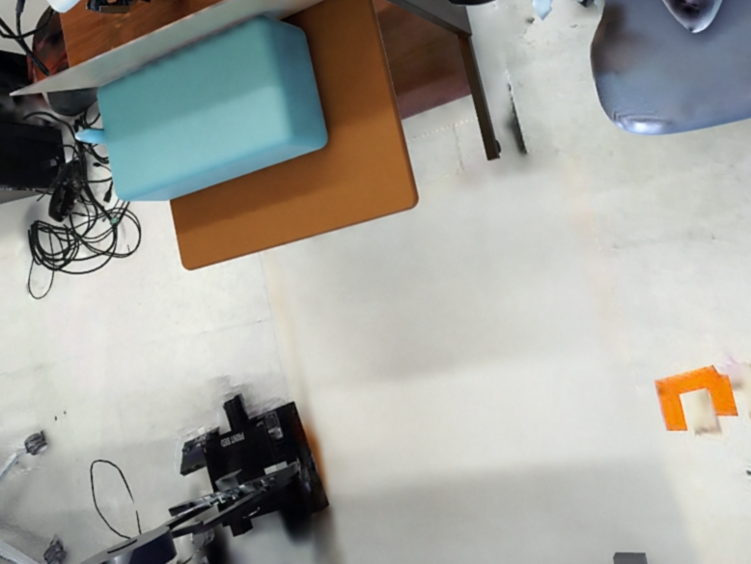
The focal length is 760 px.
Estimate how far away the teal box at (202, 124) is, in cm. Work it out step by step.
Physical size ≈ 24.0 cm
Endpoints: (178, 51), (222, 181)
Size in pixels = √((222 - 178)² + (181 - 51)²) = 137 px
Distance = focal length · physical size / size in pixels = 760 · 24.0 / 137 = 133.1 cm
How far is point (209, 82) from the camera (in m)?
1.279
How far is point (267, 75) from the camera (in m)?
1.225
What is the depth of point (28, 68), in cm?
240.5
